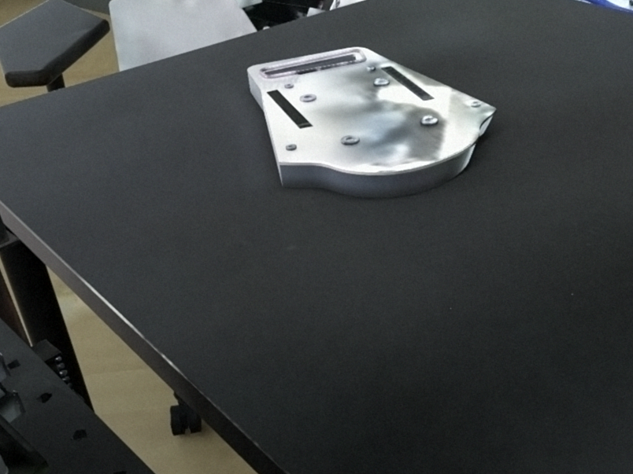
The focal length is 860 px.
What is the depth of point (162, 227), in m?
0.62
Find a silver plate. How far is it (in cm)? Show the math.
Location: (371, 151)
Edges: (271, 140), (484, 102)
Size in pixels = sqrt((484 - 271)^2 + (140 - 102)^2) = 216 px
Actual size ≈ 18.0 cm
Depth = focal length * actual size / size in pixels = 860 * 18.0 / 216 = 71.7 cm
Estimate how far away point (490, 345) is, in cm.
48.5
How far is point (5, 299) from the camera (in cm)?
43.6
